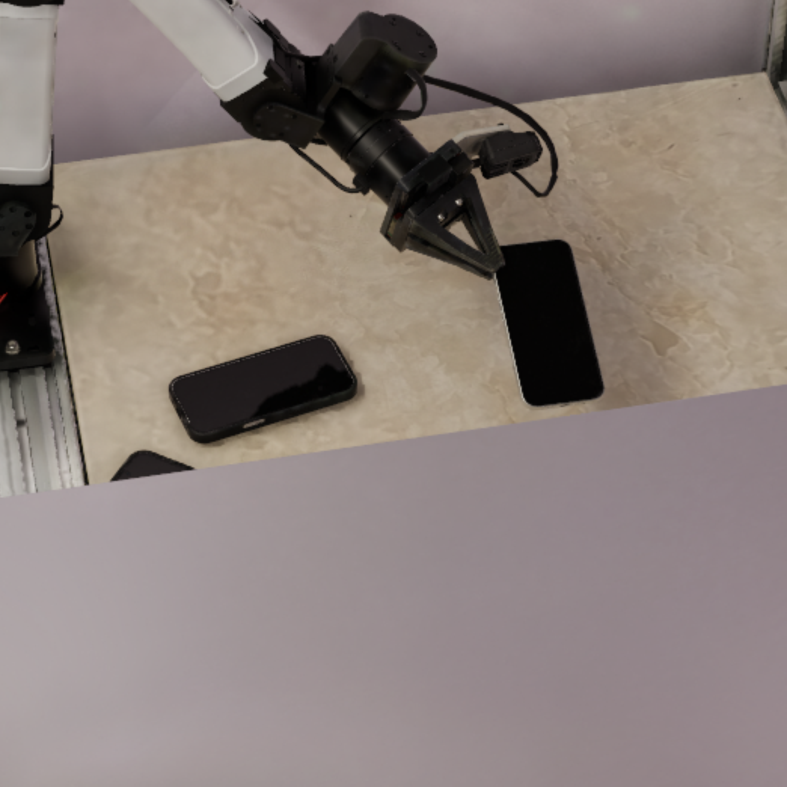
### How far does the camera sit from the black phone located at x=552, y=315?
Approximately 2.45 metres.

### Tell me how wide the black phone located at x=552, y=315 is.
Approximately 0.07 metres.

